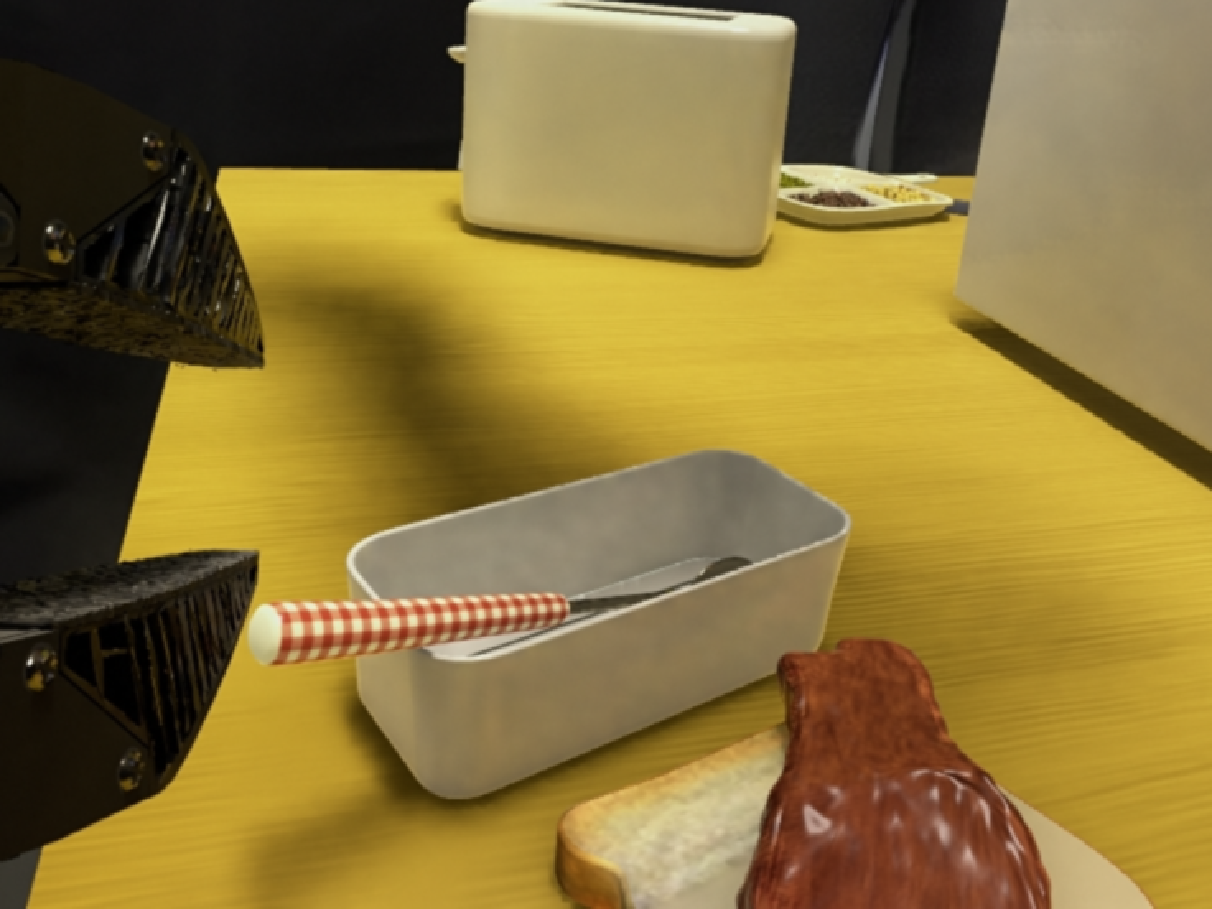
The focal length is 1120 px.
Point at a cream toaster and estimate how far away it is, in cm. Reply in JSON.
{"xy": [583, 83], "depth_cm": 75.6}
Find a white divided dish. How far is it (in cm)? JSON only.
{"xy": [873, 193], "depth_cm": 97.6}
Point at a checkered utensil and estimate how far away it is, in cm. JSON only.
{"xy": [272, 633], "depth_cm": 24.1}
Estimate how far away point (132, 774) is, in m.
0.140
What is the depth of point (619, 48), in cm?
74.3
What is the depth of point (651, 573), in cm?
39.1
